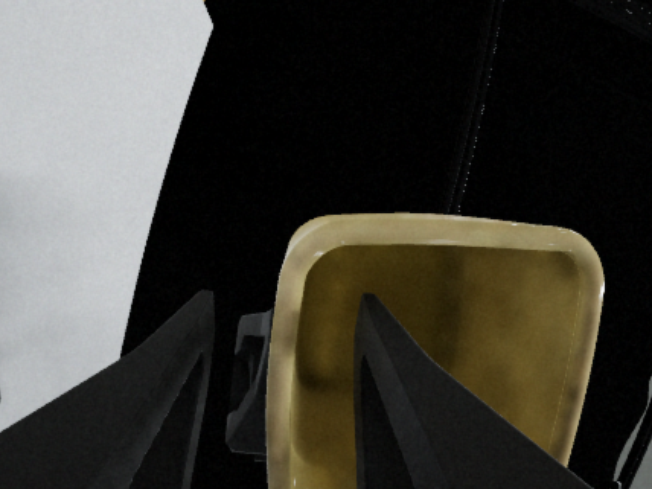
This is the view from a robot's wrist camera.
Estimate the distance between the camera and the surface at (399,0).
1.28 m

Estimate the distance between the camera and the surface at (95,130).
0.33 m

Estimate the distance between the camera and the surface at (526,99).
1.27 m

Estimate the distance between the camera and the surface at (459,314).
0.20 m

